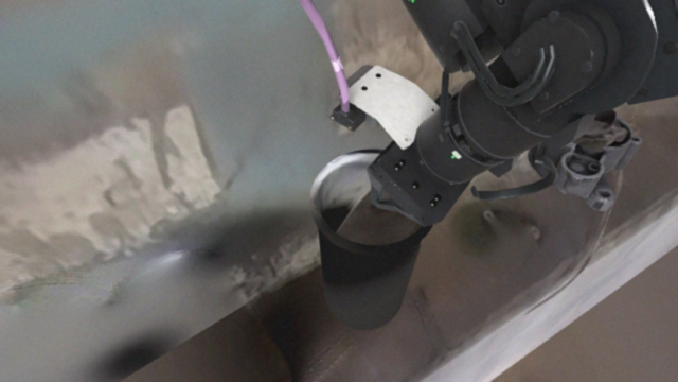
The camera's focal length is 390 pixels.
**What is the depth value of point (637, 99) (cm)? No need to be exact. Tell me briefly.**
Point (637, 99) sits 14cm from the camera.

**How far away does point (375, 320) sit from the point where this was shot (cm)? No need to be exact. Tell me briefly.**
In this image, the depth of point (375, 320) is roughly 44cm.

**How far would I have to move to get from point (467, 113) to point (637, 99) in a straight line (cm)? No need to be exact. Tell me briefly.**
Point (637, 99) lies at a distance from point (467, 113) of about 10cm.

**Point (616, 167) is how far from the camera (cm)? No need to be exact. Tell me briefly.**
Point (616, 167) appears at a camera distance of 54cm.

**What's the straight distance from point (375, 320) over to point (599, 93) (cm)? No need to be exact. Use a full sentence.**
In the real scene, point (375, 320) and point (599, 93) are separated by 35cm, point to point.

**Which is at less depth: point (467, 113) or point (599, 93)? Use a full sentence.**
In this photo, of point (467, 113) and point (599, 93), the one closer to the camera is point (599, 93).

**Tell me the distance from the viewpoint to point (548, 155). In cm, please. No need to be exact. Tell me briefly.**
From the viewpoint of this photo, point (548, 155) is 55cm away.

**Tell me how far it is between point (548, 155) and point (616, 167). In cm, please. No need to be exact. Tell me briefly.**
Between point (548, 155) and point (616, 167), the distance is 9cm.

